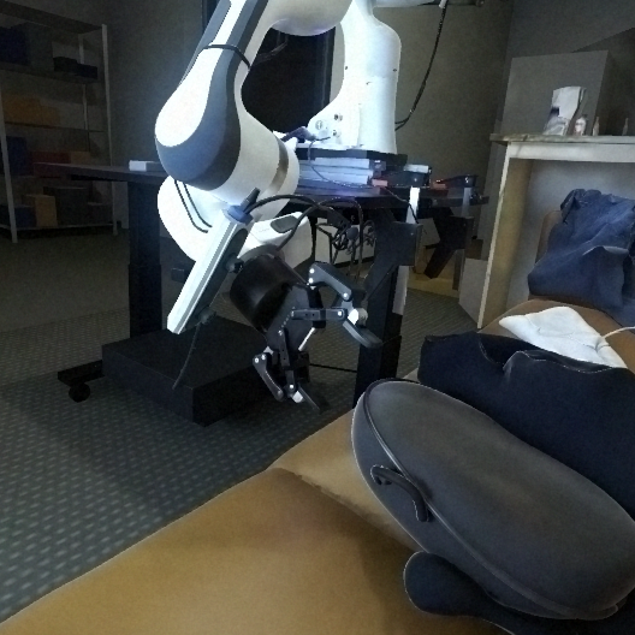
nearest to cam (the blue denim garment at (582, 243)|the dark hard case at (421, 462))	the dark hard case
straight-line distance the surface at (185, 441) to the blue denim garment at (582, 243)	1.198 m
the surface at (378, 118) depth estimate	0.966 m
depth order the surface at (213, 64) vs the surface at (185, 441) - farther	the surface at (185, 441)
